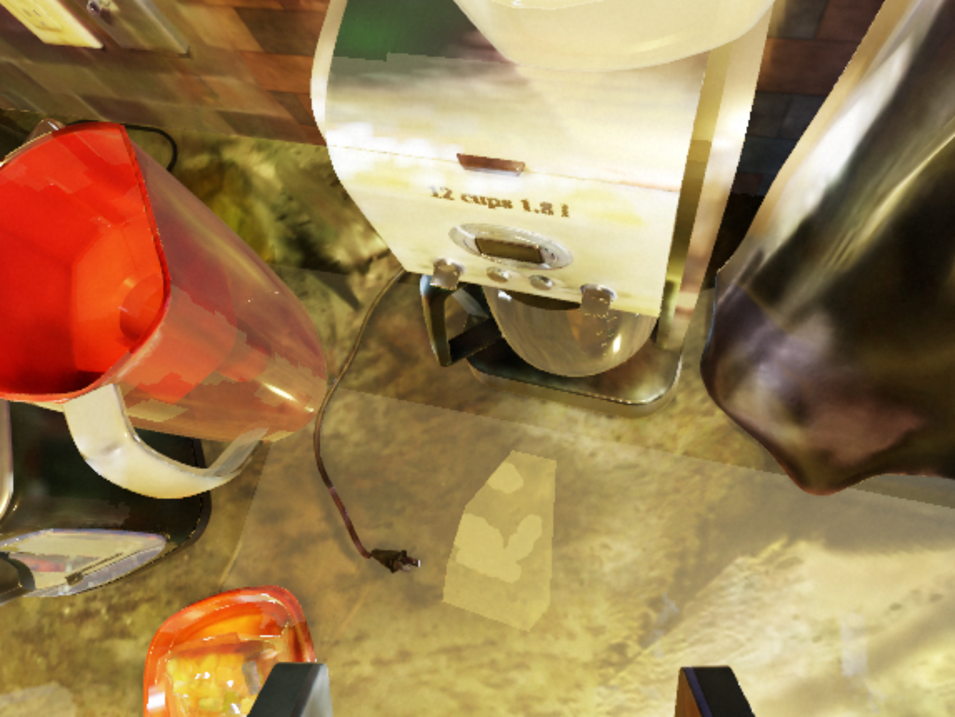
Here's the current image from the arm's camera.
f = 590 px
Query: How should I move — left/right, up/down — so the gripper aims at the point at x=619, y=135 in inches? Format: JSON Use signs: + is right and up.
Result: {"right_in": 2, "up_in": 4}
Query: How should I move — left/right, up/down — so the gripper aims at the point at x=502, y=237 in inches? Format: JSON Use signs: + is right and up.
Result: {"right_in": 0, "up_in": 2}
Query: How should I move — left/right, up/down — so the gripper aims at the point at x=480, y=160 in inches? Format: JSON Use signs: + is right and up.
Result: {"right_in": 0, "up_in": 4}
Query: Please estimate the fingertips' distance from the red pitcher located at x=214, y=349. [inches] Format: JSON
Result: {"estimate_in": 15}
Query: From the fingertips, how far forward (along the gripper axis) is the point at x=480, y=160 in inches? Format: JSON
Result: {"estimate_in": 7}
